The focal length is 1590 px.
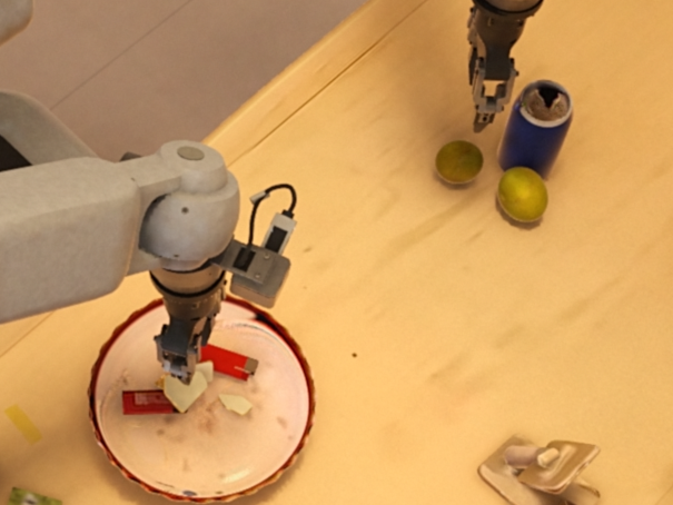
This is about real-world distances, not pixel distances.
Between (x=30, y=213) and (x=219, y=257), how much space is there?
230 mm

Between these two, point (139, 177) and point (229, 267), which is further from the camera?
point (229, 267)

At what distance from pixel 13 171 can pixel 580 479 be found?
2.320ft

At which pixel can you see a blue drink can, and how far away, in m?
(542, 126), 1.713 m

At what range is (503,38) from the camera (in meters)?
1.558

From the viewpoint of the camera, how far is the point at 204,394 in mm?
1615

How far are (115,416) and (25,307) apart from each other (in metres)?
0.420

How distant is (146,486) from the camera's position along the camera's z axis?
1.526 m

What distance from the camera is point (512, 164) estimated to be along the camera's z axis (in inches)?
70.03

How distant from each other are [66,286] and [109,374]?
0.409 metres

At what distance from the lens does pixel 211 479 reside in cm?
156.4

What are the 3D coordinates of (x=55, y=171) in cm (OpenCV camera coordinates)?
(-21.3, -6.1, 120.8)

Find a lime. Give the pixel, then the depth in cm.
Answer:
[512,190], 174.4 cm

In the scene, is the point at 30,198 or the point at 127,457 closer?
the point at 30,198

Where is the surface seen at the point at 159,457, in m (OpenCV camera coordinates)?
(-0.176, 0.204, 1.574)

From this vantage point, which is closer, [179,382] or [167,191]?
[167,191]

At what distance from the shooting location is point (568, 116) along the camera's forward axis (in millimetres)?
1723

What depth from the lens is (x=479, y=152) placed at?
1768mm

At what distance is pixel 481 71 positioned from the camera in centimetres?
157.5

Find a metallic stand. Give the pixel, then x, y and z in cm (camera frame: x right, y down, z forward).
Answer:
[554, 486], at (20.9, 22.4, 152.2)
